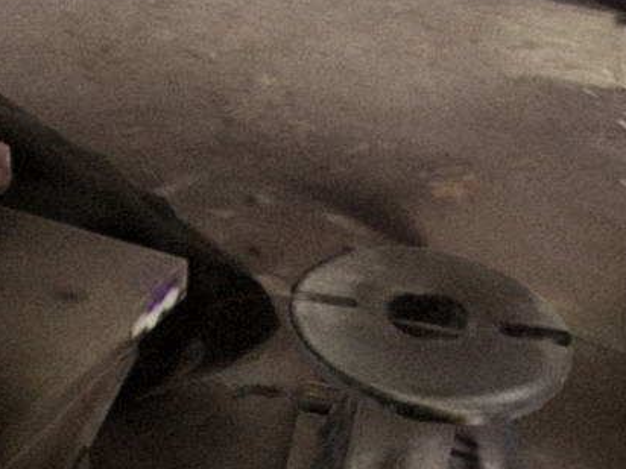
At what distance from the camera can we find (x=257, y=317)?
1.503ft

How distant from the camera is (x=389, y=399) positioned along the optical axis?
31.6 cm

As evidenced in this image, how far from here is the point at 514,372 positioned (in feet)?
1.110

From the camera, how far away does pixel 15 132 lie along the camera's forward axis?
470mm

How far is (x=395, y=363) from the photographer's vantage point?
334mm

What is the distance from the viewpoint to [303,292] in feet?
1.225

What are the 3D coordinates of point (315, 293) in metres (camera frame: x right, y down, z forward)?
(0.000, 0.026, 0.373)

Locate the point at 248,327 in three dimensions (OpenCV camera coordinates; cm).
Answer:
(-3.4, 4.9, 45.0)

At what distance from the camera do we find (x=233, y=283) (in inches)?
17.86

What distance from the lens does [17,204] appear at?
430mm

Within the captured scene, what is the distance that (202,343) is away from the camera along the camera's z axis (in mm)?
421
